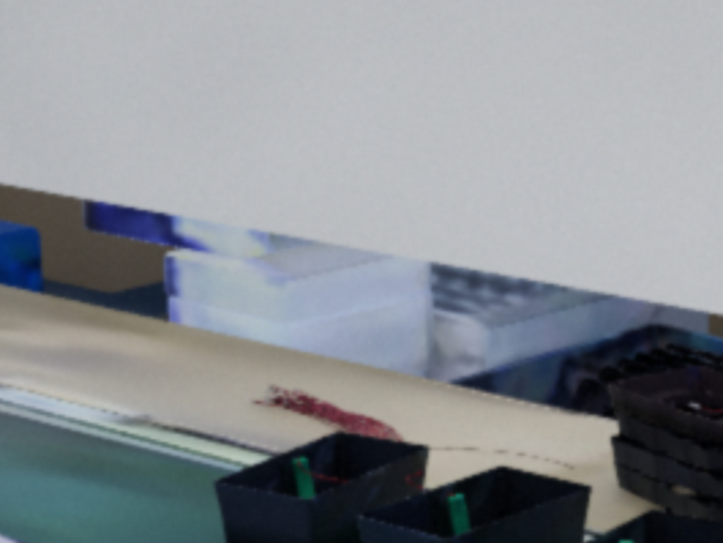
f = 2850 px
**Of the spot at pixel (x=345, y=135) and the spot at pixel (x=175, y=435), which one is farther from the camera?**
the spot at pixel (x=175, y=435)

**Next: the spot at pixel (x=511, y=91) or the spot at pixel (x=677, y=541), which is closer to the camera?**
the spot at pixel (x=511, y=91)

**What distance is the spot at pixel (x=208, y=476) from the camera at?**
395 cm

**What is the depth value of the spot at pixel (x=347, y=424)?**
414 cm

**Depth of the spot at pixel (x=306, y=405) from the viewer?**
424 cm

